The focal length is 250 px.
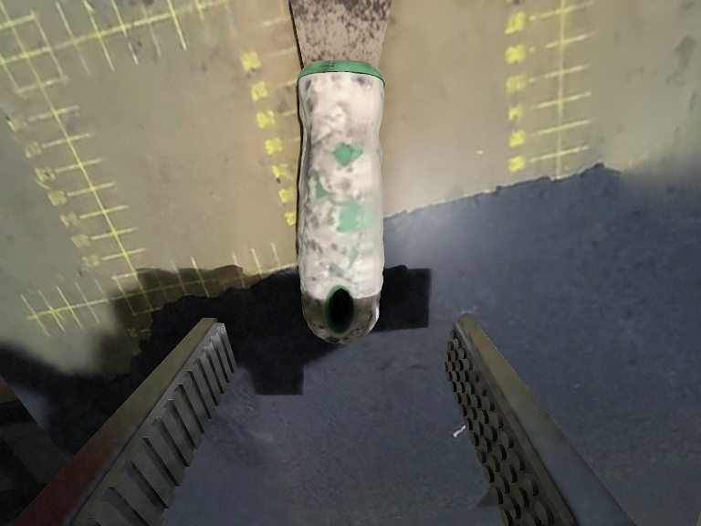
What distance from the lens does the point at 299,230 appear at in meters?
0.104

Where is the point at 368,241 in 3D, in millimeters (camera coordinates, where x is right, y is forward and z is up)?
(7, 101, 9)

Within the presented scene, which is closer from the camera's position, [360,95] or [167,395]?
[167,395]

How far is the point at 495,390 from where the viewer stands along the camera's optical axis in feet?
0.203

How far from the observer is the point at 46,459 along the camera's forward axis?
113.9 centimetres

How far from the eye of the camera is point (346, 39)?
0.314 feet

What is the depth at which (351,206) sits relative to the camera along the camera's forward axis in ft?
0.319

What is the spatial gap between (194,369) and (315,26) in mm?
125

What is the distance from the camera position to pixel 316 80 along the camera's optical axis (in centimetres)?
9.1

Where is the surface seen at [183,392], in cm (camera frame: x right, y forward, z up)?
(-4.3, 6.5, -3.3)

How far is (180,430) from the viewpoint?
6.3 cm

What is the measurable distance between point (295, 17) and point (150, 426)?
13.6 centimetres

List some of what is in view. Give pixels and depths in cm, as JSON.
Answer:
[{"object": "putty knife", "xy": [329, 127], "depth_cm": 9.2}]

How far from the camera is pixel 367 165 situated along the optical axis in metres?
0.096

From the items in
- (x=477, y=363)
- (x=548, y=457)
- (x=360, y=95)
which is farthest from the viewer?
(x=360, y=95)

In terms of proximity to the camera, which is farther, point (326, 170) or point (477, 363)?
point (326, 170)

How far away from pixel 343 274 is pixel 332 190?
0.033m

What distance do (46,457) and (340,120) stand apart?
6.427 feet
